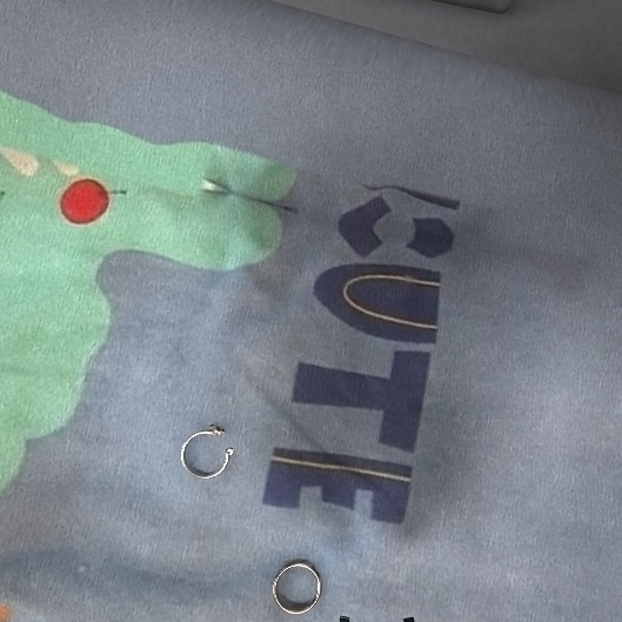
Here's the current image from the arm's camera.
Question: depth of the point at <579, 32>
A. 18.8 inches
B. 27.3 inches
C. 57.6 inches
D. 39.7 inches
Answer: A.

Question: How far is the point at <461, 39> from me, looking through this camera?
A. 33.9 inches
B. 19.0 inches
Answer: B.

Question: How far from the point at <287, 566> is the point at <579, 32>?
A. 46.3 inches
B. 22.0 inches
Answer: B.

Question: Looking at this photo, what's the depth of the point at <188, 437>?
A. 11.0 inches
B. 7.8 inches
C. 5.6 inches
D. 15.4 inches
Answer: B.

